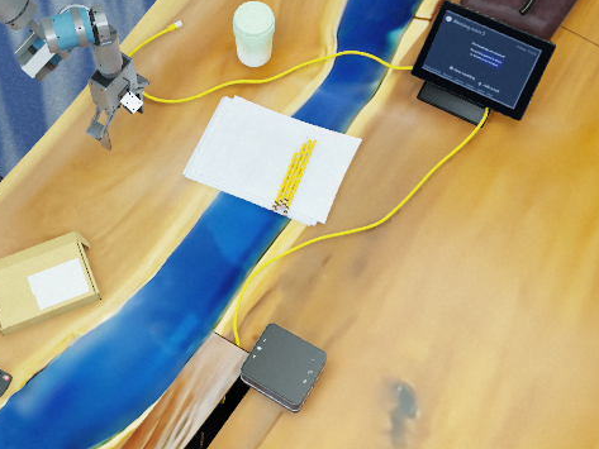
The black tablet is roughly 25 centimeters across.
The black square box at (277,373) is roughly 14 centimeters across.
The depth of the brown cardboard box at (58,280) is 200 centimeters.
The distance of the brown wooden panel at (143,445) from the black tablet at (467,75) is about 101 centimeters.
